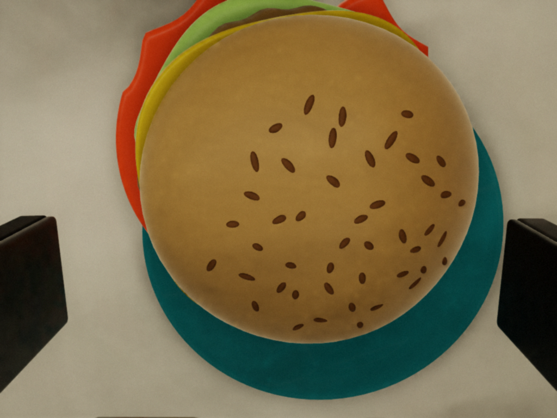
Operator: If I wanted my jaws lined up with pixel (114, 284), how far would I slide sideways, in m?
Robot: Left by 0.051 meters.
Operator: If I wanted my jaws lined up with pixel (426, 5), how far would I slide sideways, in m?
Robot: Right by 0.040 meters.
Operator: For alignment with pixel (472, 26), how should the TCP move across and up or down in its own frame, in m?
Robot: Right by 0.053 meters, up by 0.051 meters.
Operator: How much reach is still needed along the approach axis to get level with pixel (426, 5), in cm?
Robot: About 4.2 centimeters.
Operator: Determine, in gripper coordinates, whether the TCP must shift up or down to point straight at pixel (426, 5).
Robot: Up.
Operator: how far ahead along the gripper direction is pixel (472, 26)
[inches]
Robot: About 1.6 inches.
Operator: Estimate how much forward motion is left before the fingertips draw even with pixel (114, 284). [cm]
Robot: About 4.4 centimeters.
